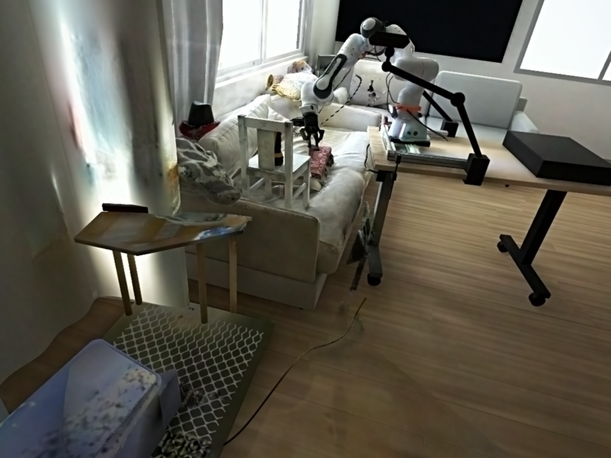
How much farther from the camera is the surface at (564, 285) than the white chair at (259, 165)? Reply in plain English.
The distance from the camera to the surface at (564, 285) exceeds that to the white chair at (259, 165) by 0.56 meters.
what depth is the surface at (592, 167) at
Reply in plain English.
The distance between the lens and the surface at (592, 167) is 1.83 meters.
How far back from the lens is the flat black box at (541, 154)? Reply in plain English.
Relative to the camera, the flat black box at (541, 154) sits at a depth of 1.92 meters.
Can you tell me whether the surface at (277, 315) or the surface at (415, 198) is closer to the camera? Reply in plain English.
The nearer to the camera, of the surface at (277, 315) and the surface at (415, 198), is the surface at (277, 315).
